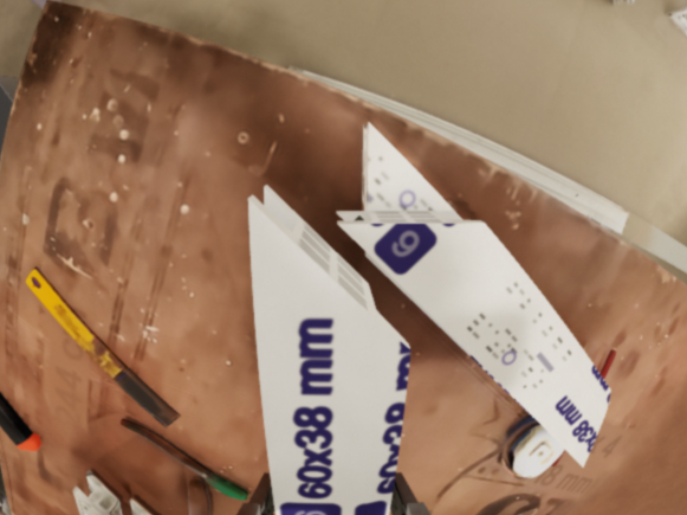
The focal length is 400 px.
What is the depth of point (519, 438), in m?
0.320
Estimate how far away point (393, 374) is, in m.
0.141
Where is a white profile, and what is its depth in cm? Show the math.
Location: (324, 456)
Edge pixels: (259, 369), (410, 359)
Apparent span = √((410 − 259)² + (369 − 359)²) = 151 px
Real span ≈ 5.5 cm
Distance from the camera = focal length × real span ÷ apparent span = 400 × 5.5 ÷ 151 = 14.6 cm
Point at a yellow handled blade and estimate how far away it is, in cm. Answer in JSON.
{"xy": [72, 322], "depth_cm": 29.2}
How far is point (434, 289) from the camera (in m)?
0.208
